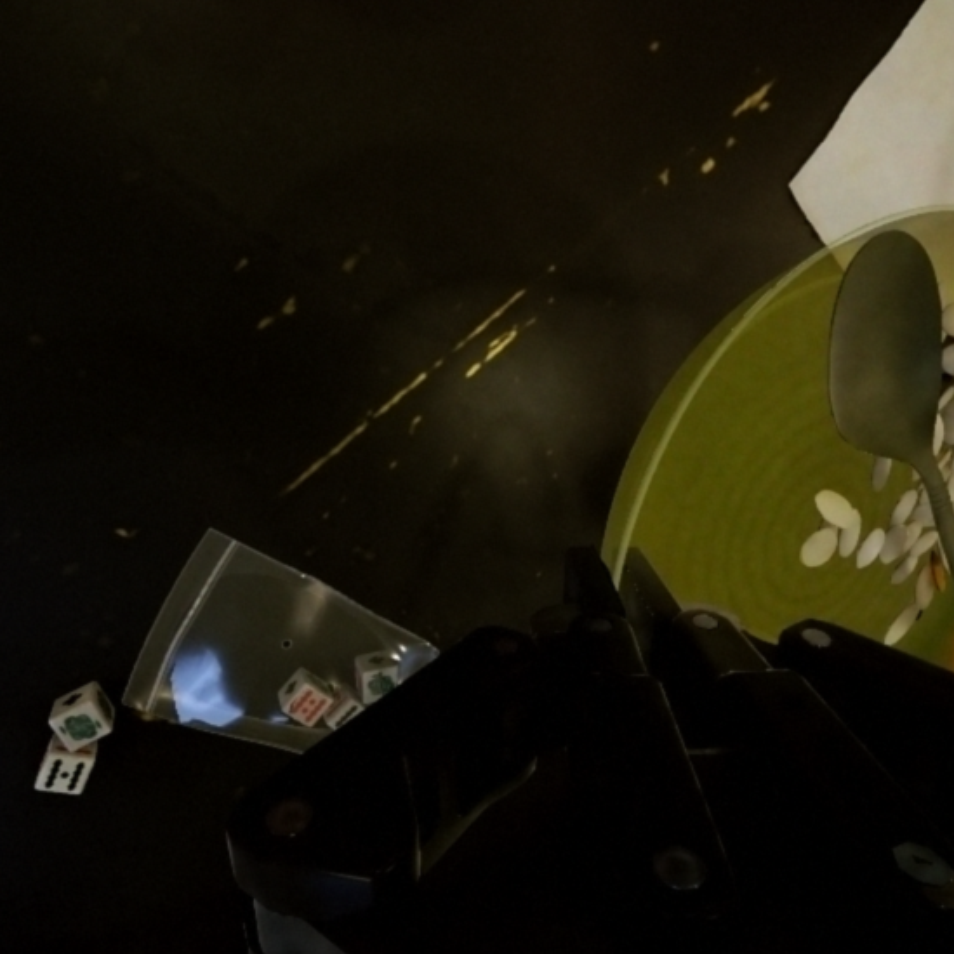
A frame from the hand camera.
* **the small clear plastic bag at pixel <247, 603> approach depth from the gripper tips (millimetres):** 84
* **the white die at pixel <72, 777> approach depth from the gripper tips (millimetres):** 52
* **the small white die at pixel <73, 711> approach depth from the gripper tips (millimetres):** 55
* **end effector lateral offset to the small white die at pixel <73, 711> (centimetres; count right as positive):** -17.8
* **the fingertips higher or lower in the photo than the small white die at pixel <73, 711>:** higher
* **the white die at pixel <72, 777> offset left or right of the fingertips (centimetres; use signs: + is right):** -18.3
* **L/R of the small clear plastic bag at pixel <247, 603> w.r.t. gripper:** left
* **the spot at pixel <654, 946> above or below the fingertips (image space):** below
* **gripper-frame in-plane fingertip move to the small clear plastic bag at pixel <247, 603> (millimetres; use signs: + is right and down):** -121, 49
